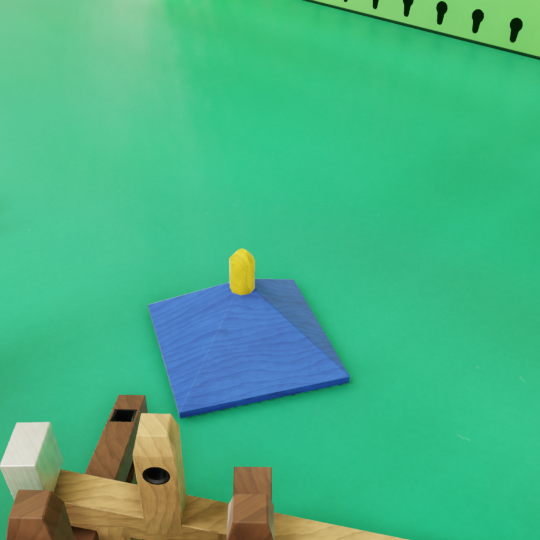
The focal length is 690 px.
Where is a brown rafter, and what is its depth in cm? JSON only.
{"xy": [254, 515], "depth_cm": 19.9}
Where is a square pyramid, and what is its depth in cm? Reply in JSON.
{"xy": [208, 345], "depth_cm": 37.1}
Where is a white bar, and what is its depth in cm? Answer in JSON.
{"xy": [27, 461], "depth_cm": 22.8}
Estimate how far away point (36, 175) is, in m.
0.579
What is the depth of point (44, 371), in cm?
39.2
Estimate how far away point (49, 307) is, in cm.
43.8
